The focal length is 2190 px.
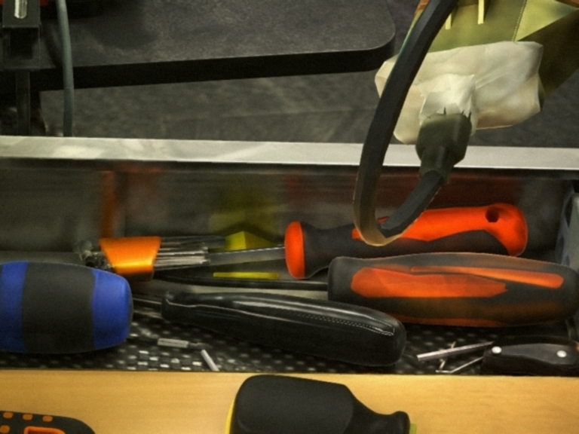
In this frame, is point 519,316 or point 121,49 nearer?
point 519,316

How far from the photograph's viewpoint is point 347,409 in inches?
28.24

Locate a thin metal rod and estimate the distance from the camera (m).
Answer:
(417,357), 0.954 m

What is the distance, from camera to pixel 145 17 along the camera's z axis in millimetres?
1154

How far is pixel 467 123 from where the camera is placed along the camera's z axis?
0.58 m

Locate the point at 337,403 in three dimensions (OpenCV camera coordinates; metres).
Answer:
(0.016, 0.061, 0.719)

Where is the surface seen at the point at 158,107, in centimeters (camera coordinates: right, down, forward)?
(-14.1, -11.8, 236.3)

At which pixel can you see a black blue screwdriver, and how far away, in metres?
[61,319], 0.925 metres

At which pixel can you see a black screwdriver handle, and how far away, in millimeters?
[378, 335], 940 millimeters

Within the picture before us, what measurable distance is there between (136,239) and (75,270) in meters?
0.07

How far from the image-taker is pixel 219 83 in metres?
2.40

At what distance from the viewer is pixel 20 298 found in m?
0.93

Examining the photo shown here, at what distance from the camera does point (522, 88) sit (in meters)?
0.58

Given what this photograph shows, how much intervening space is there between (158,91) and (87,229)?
54.96 inches

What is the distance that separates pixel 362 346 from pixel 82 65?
261 millimetres

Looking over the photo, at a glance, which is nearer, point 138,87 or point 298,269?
point 298,269

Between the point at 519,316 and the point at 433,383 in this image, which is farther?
the point at 519,316

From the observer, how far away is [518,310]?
96.2 centimetres

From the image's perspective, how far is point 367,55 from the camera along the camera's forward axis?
114.7 centimetres

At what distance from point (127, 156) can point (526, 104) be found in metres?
0.41
